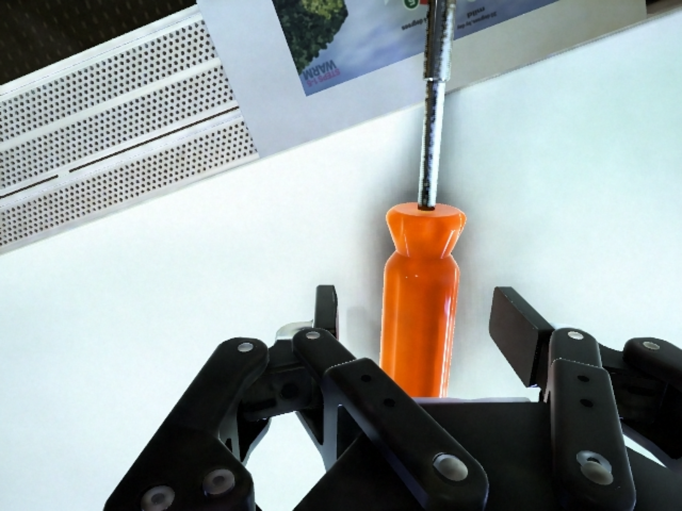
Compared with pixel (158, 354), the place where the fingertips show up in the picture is higher.
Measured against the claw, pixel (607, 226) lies right.
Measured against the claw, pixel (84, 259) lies left.
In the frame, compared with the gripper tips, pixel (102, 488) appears lower.
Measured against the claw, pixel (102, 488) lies left.
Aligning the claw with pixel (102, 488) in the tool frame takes 159 mm left and 122 mm down.
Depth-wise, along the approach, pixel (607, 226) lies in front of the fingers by 16 mm.
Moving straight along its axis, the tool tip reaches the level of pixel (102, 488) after 20 mm.
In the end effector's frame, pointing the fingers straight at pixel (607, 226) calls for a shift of 86 mm right and 27 mm up.
